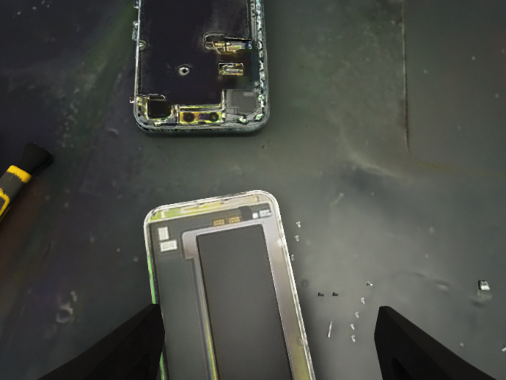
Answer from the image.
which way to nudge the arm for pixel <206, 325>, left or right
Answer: left
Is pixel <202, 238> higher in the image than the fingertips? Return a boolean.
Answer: True
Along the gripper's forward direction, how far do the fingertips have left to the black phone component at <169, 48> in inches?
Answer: 5.6
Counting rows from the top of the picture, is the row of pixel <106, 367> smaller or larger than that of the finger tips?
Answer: Larger
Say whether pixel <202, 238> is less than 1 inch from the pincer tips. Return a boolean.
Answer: False
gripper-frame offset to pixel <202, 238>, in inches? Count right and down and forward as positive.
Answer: [-1.4, 0.6, 3.0]
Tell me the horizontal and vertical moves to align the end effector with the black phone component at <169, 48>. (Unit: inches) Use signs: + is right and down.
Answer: [-2.4, -3.0]
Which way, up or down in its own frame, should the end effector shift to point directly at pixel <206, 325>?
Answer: down
